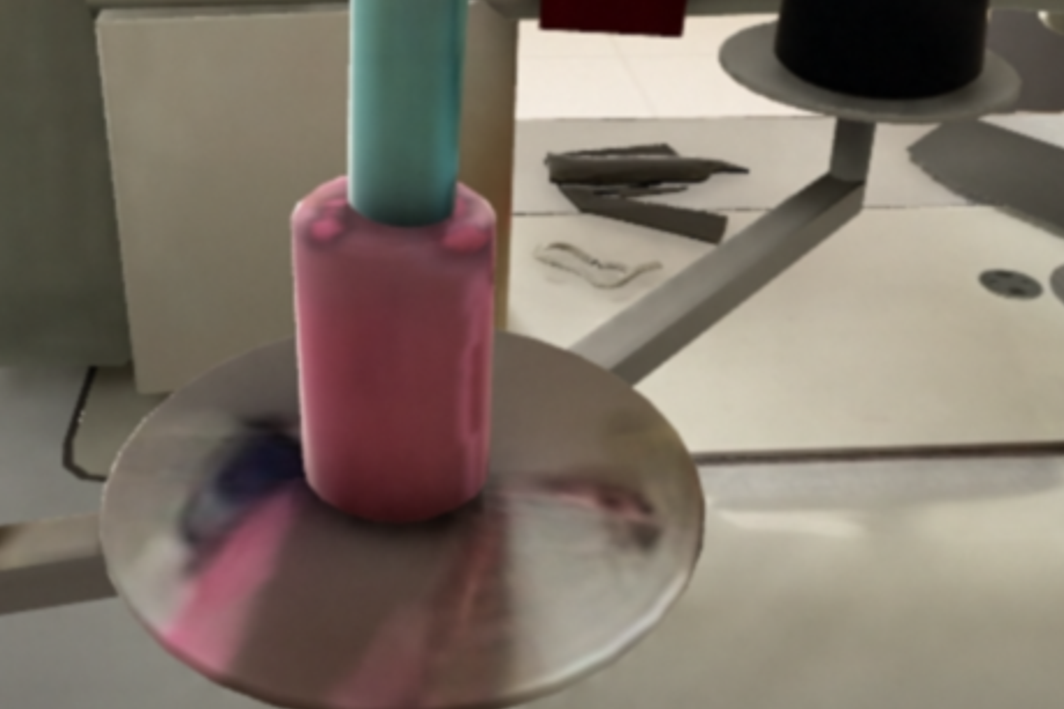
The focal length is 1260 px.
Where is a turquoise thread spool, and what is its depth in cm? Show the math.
Pixel: (402, 135)
Opposite edges: (350, 32), (465, 34)
Size in pixels = √((465 - 350)² + (34 - 32)²) = 115 px
True size ≈ 1.9 cm
Distance = focal length · true size / size in pixels = 1260 · 1.9 / 115 = 20.8 cm
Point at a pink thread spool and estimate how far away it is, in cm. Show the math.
Pixel: (406, 383)
Opposite edges: (296, 348), (490, 348)
Size in pixels = 490 - 296 = 194 px
True size ≈ 3.6 cm
Distance = focal length · true size / size in pixels = 1260 · 3.6 / 194 = 23.4 cm
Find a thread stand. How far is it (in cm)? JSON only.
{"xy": [230, 499], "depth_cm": 24.9}
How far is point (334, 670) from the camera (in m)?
0.21
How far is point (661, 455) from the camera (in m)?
0.26
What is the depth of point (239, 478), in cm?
25.4
